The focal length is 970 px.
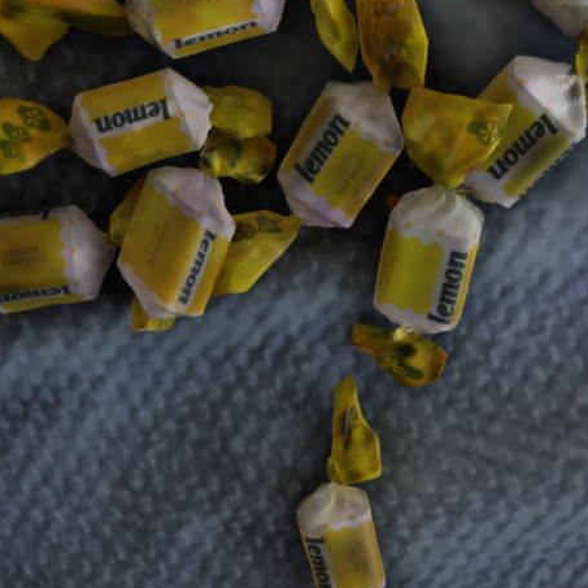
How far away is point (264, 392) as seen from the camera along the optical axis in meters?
0.183

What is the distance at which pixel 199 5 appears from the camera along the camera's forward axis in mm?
151

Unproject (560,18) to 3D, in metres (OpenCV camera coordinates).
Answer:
(0.043, -0.044, 0.156)

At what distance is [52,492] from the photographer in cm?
19.0

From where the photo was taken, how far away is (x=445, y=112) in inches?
5.78

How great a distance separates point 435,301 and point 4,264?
0.072m

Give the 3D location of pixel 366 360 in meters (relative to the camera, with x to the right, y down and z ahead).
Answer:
(0.014, 0.012, 0.181)

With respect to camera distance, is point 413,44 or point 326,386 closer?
point 413,44

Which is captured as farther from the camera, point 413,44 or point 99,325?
point 99,325

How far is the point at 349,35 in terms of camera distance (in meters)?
0.156

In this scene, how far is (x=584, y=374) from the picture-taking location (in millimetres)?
179

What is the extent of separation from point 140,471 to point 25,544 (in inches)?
1.11

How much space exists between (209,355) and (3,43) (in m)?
0.064

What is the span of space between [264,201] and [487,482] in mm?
67

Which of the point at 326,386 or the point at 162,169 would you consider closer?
the point at 162,169

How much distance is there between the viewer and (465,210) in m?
0.155

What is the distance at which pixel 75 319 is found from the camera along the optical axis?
6.90 inches
